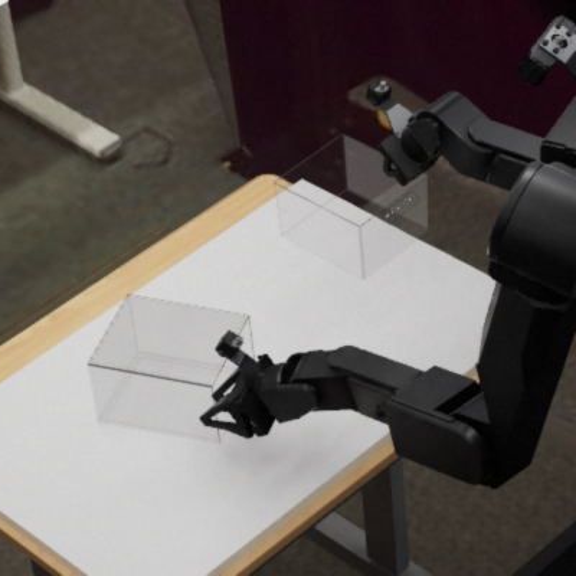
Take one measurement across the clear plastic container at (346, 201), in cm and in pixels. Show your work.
Actual span ≈ 20.4 cm
Edge pixels: (289, 171), (417, 239)
Span in pixels = √((417 - 289)² + (239 - 171)²) = 145 px
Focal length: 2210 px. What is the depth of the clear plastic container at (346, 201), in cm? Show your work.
Depth = focal length × actual span / span in pixels = 2210 × 20.4 / 145 = 310.9 cm
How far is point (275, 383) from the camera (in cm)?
290.9
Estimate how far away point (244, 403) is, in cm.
292.4
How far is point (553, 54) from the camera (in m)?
2.492
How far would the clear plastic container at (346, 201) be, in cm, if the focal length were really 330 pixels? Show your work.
Depth = focal length × actual span / span in pixels = 330 × 20.4 / 145 = 46.4 cm
